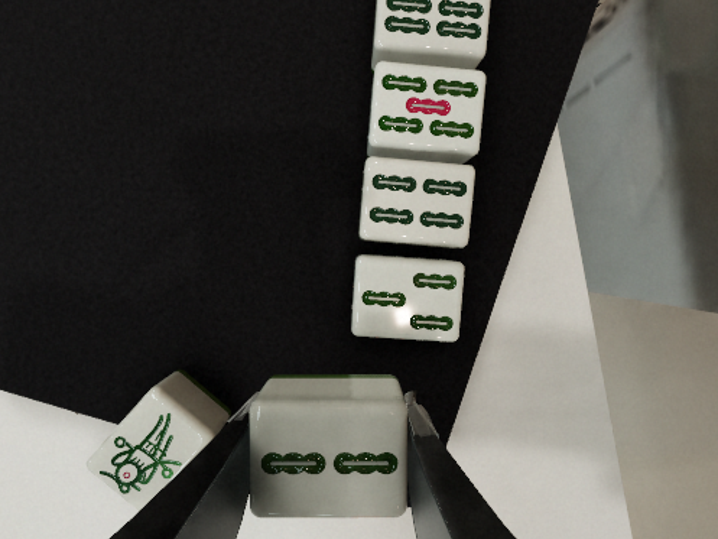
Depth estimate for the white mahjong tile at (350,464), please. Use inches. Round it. Around 3 in
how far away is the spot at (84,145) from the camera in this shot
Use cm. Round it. Around 14 cm
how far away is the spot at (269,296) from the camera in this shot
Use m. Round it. Around 0.15 m
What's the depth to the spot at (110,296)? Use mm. Around 143 mm
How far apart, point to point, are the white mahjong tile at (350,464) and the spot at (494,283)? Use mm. Around 102 mm
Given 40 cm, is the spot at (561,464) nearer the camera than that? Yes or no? Yes
